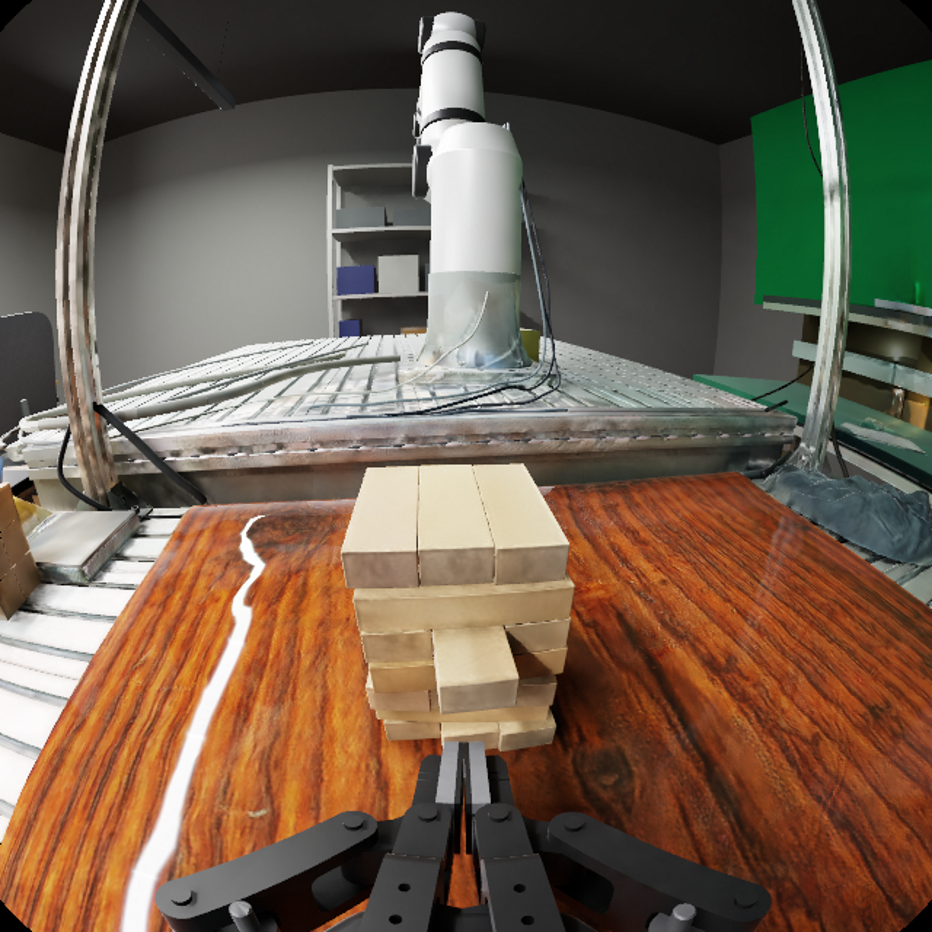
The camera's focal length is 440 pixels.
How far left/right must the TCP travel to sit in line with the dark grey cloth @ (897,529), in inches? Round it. right 16in
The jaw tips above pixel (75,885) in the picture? yes
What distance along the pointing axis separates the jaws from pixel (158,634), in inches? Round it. approx. 4in
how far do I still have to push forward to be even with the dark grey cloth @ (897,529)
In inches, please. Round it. approx. 6in
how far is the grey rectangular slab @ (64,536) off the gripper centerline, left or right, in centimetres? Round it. left 36cm
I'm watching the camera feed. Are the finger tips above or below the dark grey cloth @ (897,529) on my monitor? below
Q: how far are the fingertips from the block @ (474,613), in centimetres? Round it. approx. 6cm
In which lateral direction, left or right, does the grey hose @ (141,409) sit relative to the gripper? left
